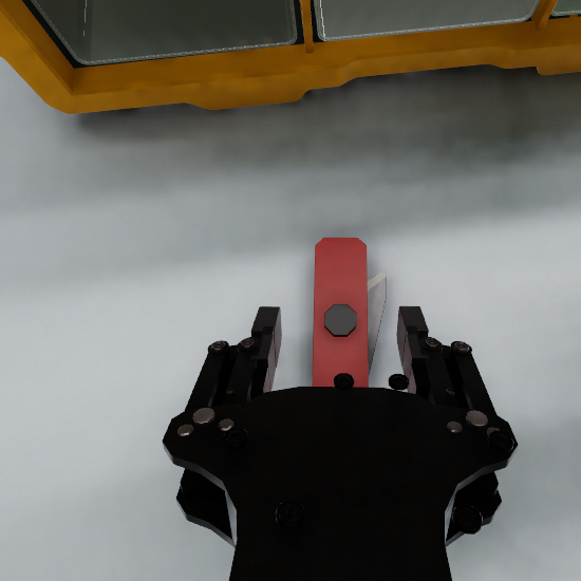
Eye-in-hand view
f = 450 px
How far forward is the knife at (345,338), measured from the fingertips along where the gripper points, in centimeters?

Looking down the gripper's axis, the fingertips are behind the knife at (345,338) by 0.7 cm.

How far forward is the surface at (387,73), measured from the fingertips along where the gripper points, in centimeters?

Looking down the gripper's axis, the fingertips are behind the surface at (387,73) by 11.5 cm.

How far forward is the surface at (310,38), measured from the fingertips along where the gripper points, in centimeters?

Looking down the gripper's axis, the fingertips are behind the surface at (310,38) by 9.8 cm.

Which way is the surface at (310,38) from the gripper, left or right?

Measured against the claw, the surface at (310,38) lies left.

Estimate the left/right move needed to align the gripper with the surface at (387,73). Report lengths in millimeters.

Laterally, the surface at (387,73) lies away from the gripper tips by 26 mm right.

